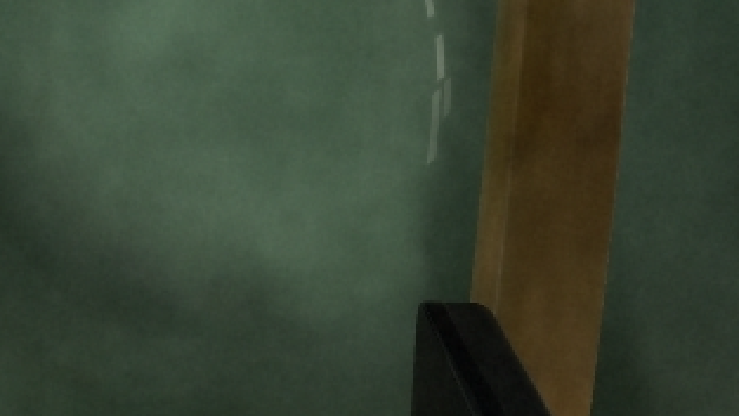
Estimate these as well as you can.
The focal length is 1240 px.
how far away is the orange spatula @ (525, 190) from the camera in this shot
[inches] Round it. Roughly 6 inches.
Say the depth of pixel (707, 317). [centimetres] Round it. Roughly 21 centimetres.
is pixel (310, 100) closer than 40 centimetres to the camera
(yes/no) Yes.
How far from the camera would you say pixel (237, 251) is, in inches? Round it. Roughly 9 inches.
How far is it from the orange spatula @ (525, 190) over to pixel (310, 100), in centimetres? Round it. Roughly 9 centimetres.
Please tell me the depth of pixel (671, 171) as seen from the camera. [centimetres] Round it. Roughly 22 centimetres.
